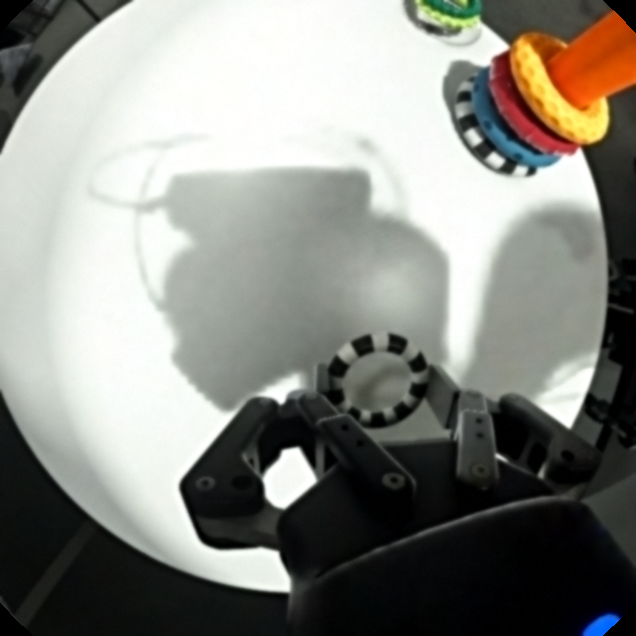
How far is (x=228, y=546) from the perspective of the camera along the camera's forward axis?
0.067 m

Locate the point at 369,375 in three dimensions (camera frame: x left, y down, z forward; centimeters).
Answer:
(-4.4, 4.9, 24.8)

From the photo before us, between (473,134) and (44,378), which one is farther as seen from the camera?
(44,378)

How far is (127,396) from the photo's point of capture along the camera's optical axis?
26.5cm

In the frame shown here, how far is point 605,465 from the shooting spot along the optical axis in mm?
299

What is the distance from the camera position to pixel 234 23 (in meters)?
0.179

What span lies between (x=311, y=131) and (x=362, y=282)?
0.132 meters

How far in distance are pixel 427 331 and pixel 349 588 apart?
8.93 inches

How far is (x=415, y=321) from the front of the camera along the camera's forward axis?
236 mm

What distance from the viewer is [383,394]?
25.1 cm

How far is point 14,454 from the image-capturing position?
1.582ft

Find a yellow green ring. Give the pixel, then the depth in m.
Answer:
[433,12], 0.144 m

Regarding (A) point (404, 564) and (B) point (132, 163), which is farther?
(B) point (132, 163)

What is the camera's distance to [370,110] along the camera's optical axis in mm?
200

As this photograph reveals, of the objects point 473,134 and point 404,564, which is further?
point 473,134

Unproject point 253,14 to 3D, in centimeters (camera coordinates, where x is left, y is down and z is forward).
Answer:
(6.4, -30.4, 17.6)

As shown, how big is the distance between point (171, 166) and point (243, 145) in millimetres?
69

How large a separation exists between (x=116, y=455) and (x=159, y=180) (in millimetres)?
329
